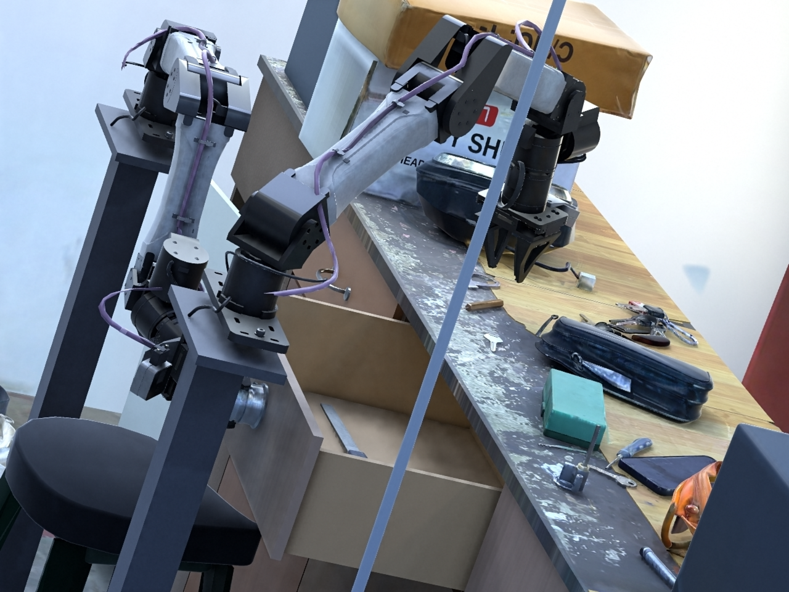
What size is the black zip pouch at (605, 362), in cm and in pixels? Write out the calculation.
Actual span ≈ 21.6 cm
Edge pixels: (541, 337), (705, 402)
Span in the image = sqrt((705 - 541)^2 + (402 - 337)^2) = 176 px
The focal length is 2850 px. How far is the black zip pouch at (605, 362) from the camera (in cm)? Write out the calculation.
Distance = focal length * actual span / span in the image = 2850 * 21.6 / 176 = 349.8 cm
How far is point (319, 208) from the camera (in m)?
3.150
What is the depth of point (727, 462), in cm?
281.3
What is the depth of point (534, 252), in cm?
360.9
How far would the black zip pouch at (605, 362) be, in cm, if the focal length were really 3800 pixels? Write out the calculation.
Distance = focal length * actual span / span in the image = 3800 * 21.6 / 176 = 466.4 cm
